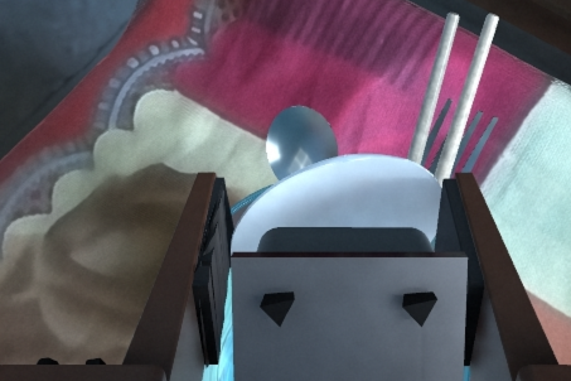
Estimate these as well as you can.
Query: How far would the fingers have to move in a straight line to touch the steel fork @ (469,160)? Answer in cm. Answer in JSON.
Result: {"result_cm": 13.7}
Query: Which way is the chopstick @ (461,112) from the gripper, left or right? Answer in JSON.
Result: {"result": "right"}
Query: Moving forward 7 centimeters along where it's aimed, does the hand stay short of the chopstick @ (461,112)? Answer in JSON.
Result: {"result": true}
